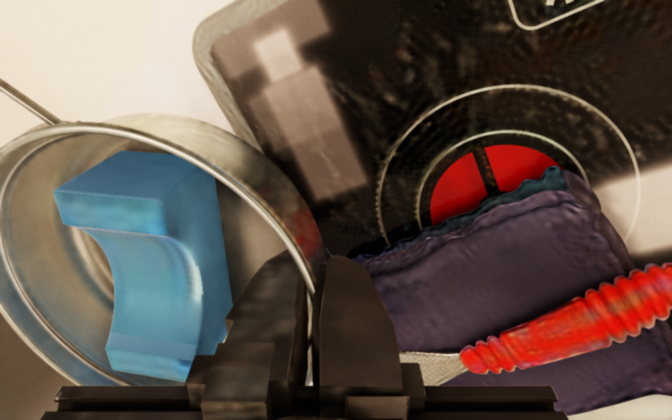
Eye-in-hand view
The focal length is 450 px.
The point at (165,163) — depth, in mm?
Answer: 123 mm.
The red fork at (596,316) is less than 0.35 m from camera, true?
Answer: Yes.
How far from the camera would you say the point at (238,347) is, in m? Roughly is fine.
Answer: 0.09 m.
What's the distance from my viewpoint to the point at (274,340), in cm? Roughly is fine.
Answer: 9 cm.
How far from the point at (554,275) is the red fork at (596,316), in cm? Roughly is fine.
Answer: 2 cm.
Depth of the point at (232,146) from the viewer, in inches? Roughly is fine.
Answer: 4 in.
